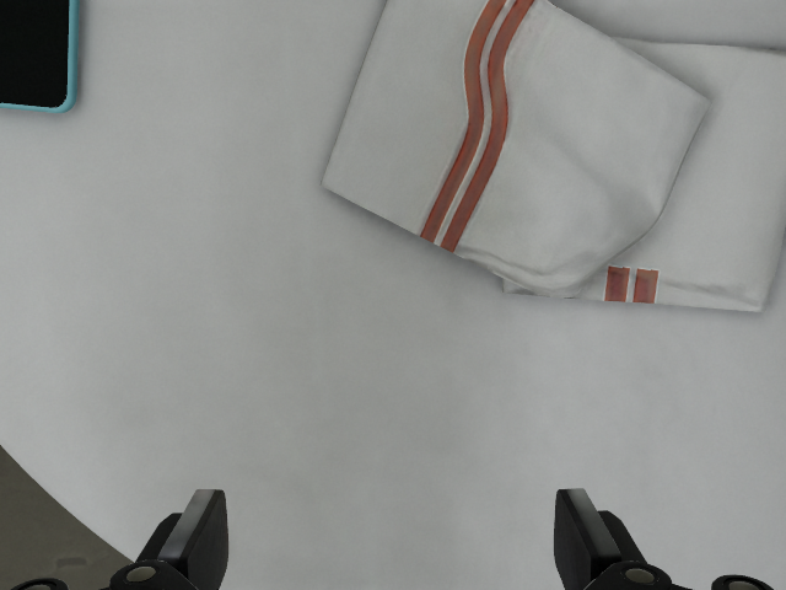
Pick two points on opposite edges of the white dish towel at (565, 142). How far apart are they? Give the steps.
True size ~ 14.6 cm
Edges: (533, 294), (591, 25)
Size in the image = sqrt((591 - 533)**2 + (294 - 25)**2) = 275 px
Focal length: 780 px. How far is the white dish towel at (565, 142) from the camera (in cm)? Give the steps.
Distance from the camera = focal length * true size / size in the image = 780 * 14.6 / 275 = 41.4 cm
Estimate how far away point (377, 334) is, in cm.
46.9
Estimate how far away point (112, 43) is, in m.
0.45
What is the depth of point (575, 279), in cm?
43.4
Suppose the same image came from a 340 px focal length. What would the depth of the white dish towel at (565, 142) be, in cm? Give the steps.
Distance from the camera = focal length * true size / size in the image = 340 * 14.6 / 275 = 18.1 cm
